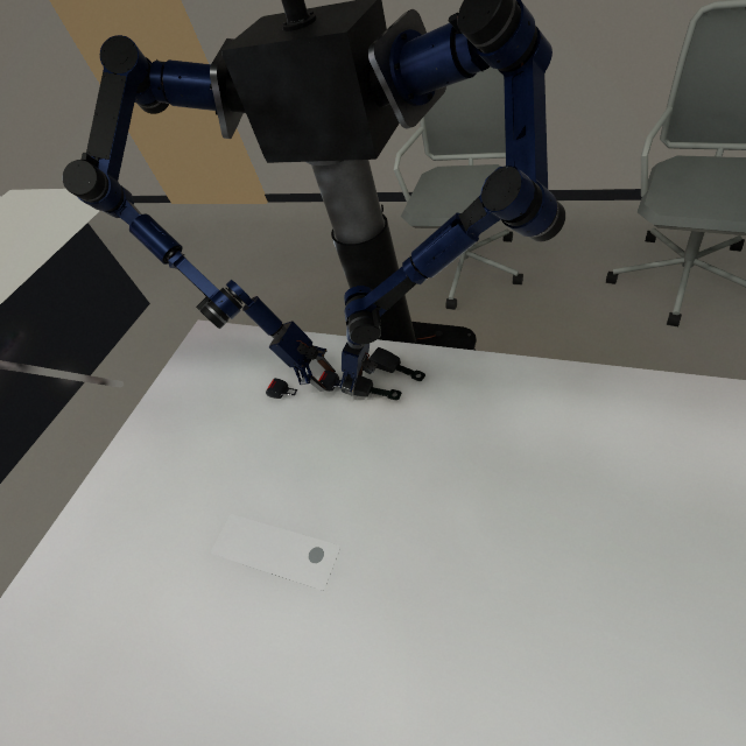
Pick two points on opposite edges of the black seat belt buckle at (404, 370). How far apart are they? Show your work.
Physical span ≈ 15.6 cm
Opposite edges: (372, 354), (423, 379)
Apparent span = √((423 - 372)² + (379 - 354)²) = 57 px
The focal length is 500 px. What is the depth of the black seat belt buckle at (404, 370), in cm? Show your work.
Depth = focal length × physical span / apparent span = 500 × 15.6 / 57 = 136.8 cm
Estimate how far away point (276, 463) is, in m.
1.224
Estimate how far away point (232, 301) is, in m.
1.125
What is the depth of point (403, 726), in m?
0.829
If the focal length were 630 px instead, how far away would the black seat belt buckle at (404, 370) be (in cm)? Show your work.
Depth = focal length × physical span / apparent span = 630 × 15.6 / 57 = 172.4 cm
